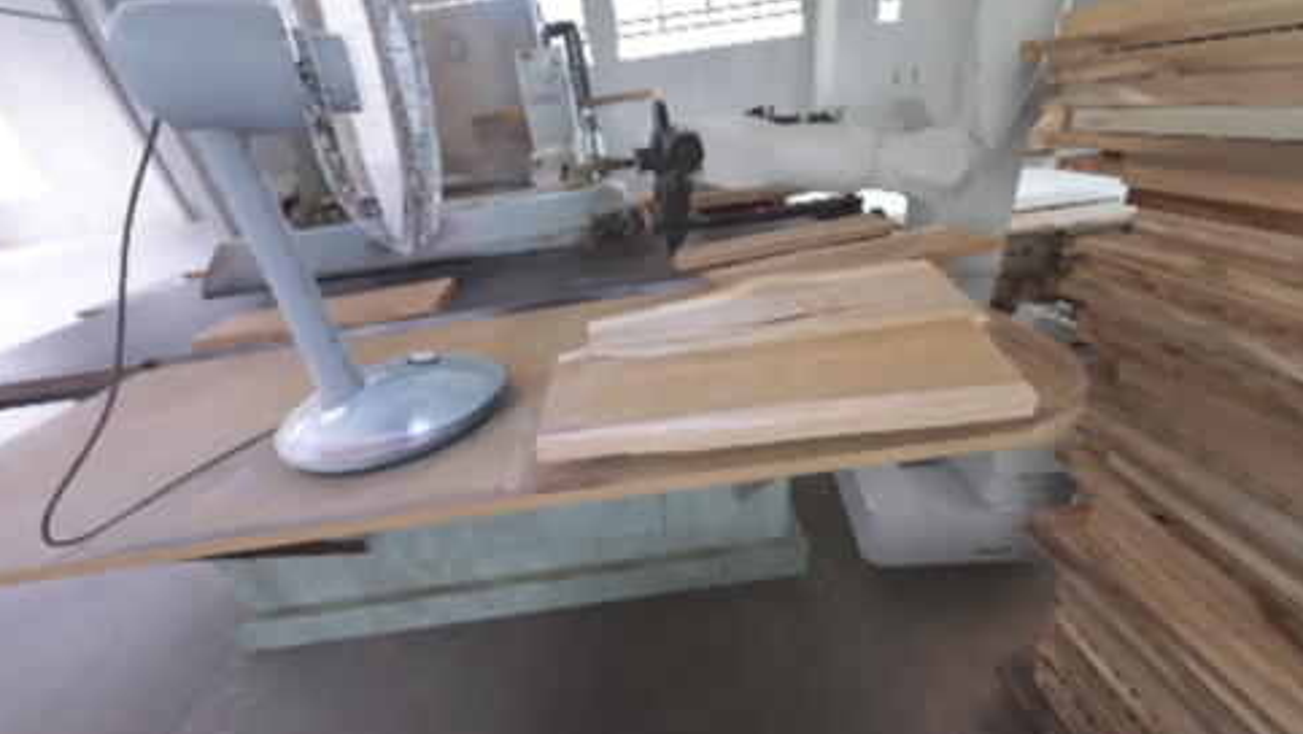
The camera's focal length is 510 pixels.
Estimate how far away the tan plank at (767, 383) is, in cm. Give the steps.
True span ≈ 47.1 cm
Edge pixels: (545, 408), (1006, 357)
Span in the image = sqrt((1006 - 545)^2 + (408 - 357)^2) = 464 px
Depth = focal length * true span / span in the image = 510 * 47.1 / 464 = 51.8 cm
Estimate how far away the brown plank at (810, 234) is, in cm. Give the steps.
True span ≈ 47.9 cm
Edge pixels: (671, 260), (892, 220)
Span in the image = sqrt((892 - 671)^2 + (260 - 220)^2) = 225 px
Depth = focal length * true span / span in the image = 510 * 47.9 / 225 = 108.6 cm
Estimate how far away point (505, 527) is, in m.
1.340
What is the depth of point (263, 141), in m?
1.090
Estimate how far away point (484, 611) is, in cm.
146.4
